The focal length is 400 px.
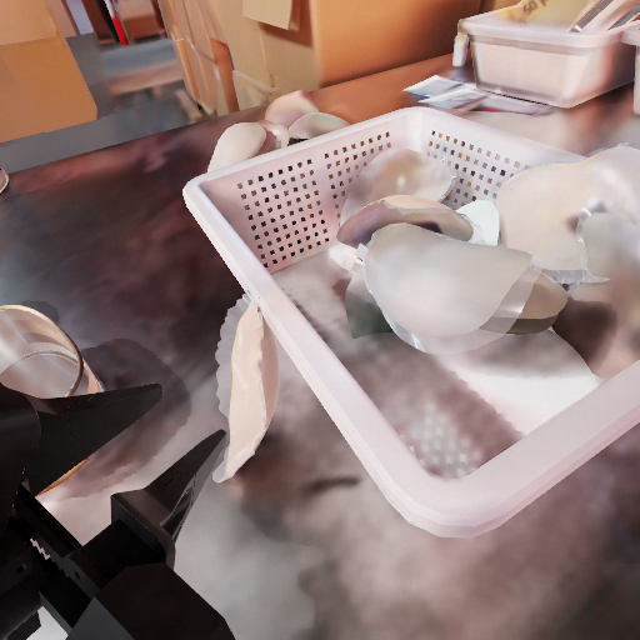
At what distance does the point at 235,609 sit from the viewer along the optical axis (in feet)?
0.794

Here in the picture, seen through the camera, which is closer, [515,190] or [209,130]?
[515,190]

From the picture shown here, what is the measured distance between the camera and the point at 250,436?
304mm

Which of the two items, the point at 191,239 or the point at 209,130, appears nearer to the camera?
the point at 191,239

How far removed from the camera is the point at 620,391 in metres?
0.181

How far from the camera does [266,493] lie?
29.1cm

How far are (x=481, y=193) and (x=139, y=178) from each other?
62.7 centimetres

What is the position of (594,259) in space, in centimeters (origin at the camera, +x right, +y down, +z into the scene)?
(22.2, -4.9, 32.0)

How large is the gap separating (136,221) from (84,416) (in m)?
0.510

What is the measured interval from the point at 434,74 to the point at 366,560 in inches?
44.05

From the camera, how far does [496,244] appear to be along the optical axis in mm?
369

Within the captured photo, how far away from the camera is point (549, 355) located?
0.346m

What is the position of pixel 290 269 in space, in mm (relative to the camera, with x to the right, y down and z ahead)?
(-36, -62, 483)

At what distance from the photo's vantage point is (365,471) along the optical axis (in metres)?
0.293

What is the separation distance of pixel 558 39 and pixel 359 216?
59.9 centimetres

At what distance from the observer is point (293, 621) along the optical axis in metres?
0.234

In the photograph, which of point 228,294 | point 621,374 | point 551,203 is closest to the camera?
point 621,374
